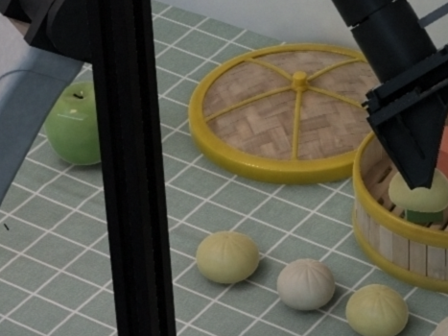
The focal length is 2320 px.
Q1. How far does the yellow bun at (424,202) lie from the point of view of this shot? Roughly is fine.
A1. 198cm

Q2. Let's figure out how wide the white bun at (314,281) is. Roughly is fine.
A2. 5cm

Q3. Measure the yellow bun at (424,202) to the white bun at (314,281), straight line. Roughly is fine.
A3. 13cm

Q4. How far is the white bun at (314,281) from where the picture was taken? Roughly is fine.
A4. 204cm

